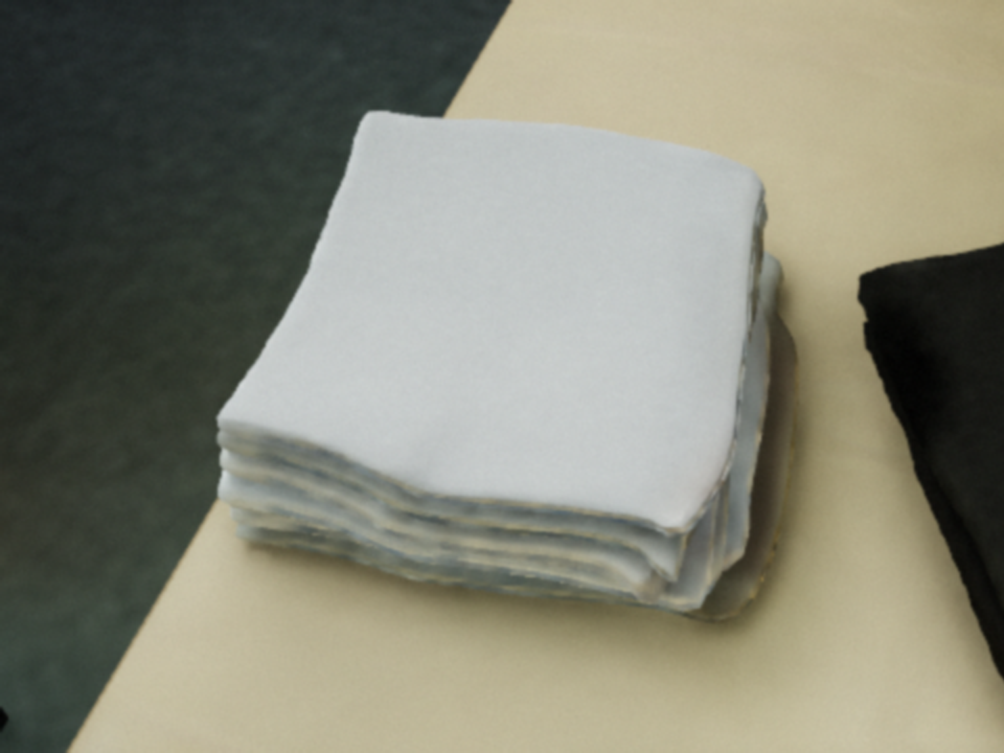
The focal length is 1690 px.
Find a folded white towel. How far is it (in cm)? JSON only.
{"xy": [538, 356], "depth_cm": 52.6}
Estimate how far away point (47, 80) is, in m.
1.91
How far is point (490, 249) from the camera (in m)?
0.56
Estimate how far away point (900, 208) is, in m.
0.65
